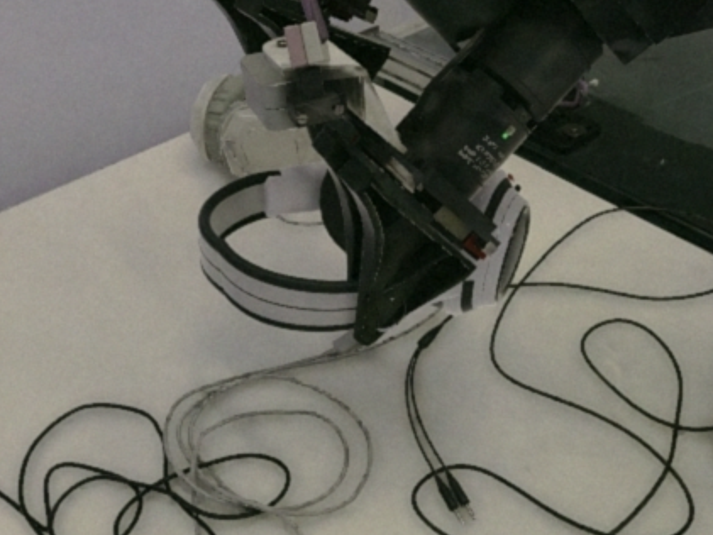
The z-distance from the camera to point (202, 412) is 65.7 cm.
The distance separating point (679, 146) and point (49, 469) is roughly 70.2 cm.
Seen from the camera, point (49, 469) lies at a depth of 62.1 cm.
Point (679, 146) is more remote from the camera than point (270, 347) by 18.5 cm.
Point (202, 412) and point (649, 5) sit about 45.2 cm from each other.
The distance between the lens and point (132, 180) is 92.0 cm.
The vector from point (132, 180) to point (270, 347) has a length of 32.3 cm.
The camera sees point (354, 383) at a depth of 66.8 cm.
